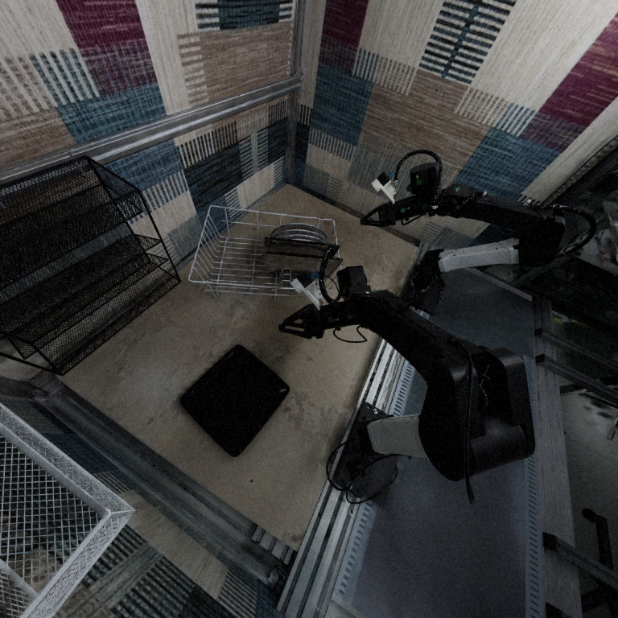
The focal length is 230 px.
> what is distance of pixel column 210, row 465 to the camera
51.5 centimeters.
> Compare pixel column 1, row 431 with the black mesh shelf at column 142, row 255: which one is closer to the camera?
Pixel column 1, row 431.
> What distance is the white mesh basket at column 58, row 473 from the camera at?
19.1 centimeters.
